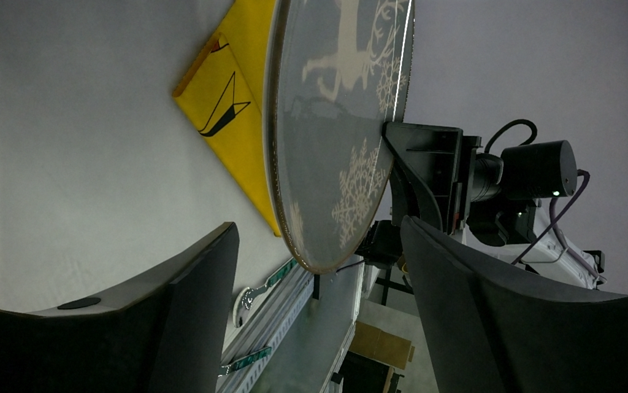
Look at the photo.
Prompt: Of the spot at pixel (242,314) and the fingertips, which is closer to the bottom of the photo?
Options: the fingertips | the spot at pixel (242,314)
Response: the spot at pixel (242,314)

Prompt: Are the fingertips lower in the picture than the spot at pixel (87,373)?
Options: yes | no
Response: no

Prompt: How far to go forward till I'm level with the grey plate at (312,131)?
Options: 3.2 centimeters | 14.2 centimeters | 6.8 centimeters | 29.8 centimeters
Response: 6.8 centimeters

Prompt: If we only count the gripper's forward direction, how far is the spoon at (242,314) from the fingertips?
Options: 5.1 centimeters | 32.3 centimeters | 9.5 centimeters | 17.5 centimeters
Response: 9.5 centimeters

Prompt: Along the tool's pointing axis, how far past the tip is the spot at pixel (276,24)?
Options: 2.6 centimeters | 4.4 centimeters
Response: 4.4 centimeters

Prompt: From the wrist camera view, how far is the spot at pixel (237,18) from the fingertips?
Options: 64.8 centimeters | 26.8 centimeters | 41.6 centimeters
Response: 26.8 centimeters

